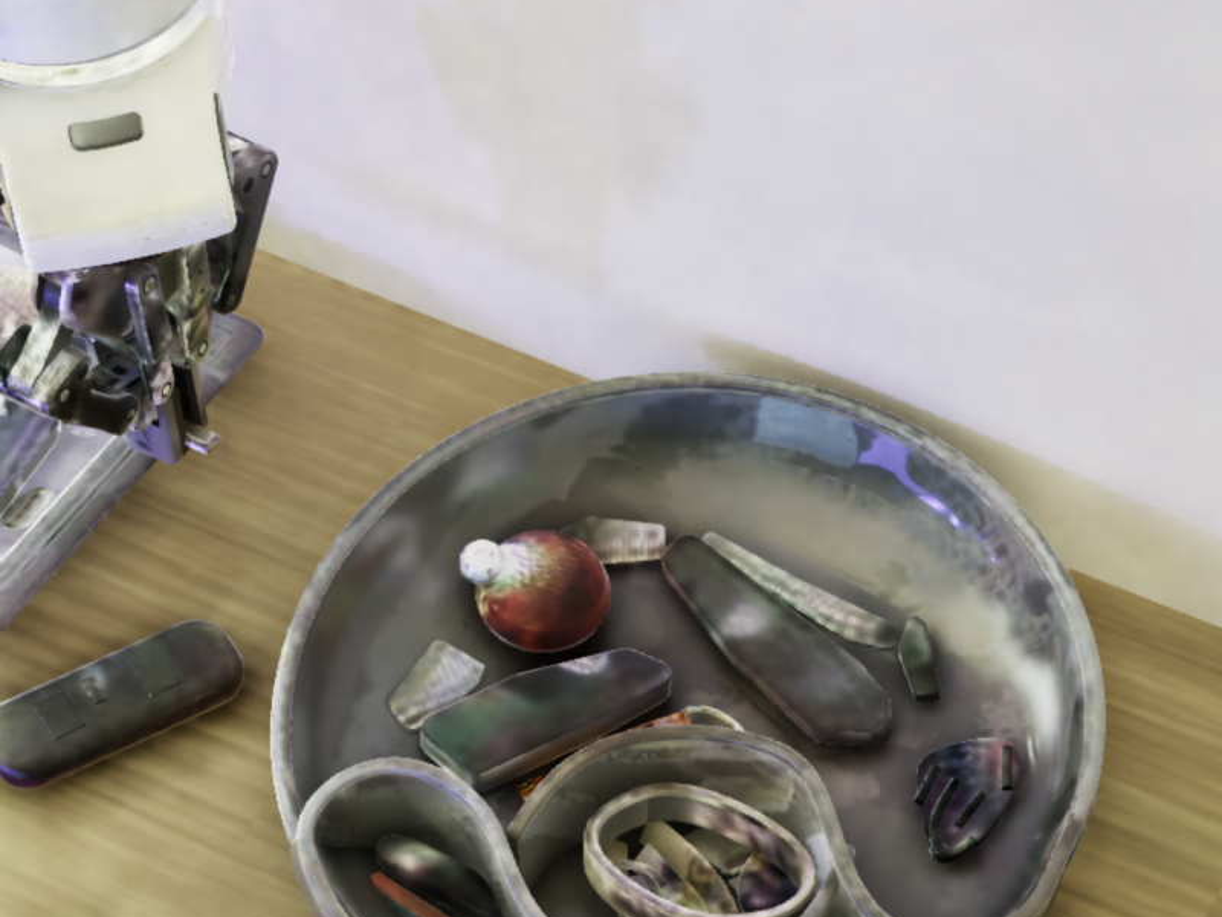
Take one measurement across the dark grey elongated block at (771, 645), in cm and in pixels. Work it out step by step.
Real size: about 2.8 cm
Edges: (744, 675), (800, 616)
Size in pixels = sqrt((800 - 744)^2 + (675 - 616)^2) = 81 px
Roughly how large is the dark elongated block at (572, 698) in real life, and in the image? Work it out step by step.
Real size: about 8.3 cm
Edges: (437, 762), (656, 659)
Size in pixels = sqrt((656 - 437)^2 + (762 - 659)^2) = 242 px
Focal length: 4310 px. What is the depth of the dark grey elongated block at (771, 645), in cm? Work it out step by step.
Depth = focal length * real size / size in pixels = 4310 * 2.8 / 81 = 149.0 cm
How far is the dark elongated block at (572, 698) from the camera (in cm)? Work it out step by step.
Depth = focal length * real size / size in pixels = 4310 * 8.3 / 242 = 147.8 cm
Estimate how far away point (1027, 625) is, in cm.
147.0
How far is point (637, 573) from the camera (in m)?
1.51
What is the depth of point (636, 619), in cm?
149.5
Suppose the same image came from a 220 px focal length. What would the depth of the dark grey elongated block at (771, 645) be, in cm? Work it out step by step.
Depth = focal length * real size / size in pixels = 220 * 2.8 / 81 = 7.6 cm
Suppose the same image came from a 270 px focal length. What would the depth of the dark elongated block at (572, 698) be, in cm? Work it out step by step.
Depth = focal length * real size / size in pixels = 270 * 8.3 / 242 = 9.3 cm
